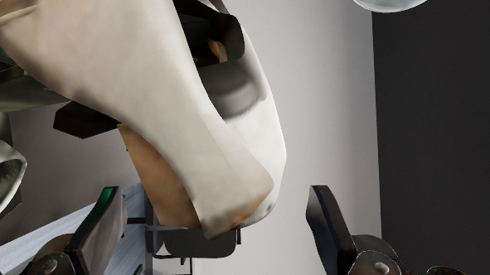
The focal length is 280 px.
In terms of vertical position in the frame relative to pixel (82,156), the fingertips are further down.
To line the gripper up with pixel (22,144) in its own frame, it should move 18.2 cm to the left and 3.7 cm down.
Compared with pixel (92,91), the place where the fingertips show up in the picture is lower.
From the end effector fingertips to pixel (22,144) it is 21.5 cm.
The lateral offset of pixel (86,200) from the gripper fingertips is 18.1 cm to the left.
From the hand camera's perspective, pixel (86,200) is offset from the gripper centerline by 16.1 cm down.
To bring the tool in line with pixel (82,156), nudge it left.
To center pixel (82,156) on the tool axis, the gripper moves 18.2 cm to the left and 10.5 cm down.
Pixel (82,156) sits 36.5 cm from the camera.
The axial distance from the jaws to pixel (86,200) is 17.8 cm.
